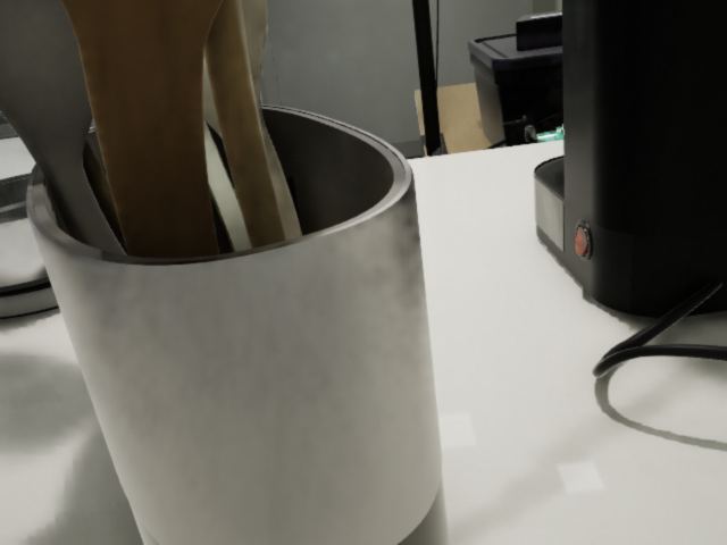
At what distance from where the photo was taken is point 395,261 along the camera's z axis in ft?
0.496

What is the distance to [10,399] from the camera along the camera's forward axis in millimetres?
350

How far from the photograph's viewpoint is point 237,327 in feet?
0.445

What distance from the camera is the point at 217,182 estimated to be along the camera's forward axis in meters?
0.283

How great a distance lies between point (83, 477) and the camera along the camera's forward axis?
282 millimetres

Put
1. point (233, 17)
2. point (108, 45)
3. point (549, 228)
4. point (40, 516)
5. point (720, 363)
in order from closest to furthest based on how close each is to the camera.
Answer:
point (108, 45) → point (233, 17) → point (40, 516) → point (720, 363) → point (549, 228)

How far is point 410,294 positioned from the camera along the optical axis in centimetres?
15.9

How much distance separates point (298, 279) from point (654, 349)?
0.567 ft

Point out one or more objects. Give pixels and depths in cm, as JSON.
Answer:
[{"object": "wooden spoon", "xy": [247, 161], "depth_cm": 17.9}, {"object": "black box", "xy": [527, 39], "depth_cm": 120.6}]

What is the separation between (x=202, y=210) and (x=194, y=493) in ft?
0.230

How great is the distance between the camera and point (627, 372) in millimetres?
299

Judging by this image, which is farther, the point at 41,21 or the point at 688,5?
the point at 688,5

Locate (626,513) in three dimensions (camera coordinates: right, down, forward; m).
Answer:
(0.089, 0.082, 0.226)

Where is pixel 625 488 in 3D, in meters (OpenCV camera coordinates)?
(0.093, 0.077, 0.236)

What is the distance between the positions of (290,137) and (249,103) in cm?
11.7

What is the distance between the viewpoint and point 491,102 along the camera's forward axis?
4.252 ft

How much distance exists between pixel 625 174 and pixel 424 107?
3.550 feet

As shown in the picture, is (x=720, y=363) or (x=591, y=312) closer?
(x=720, y=363)
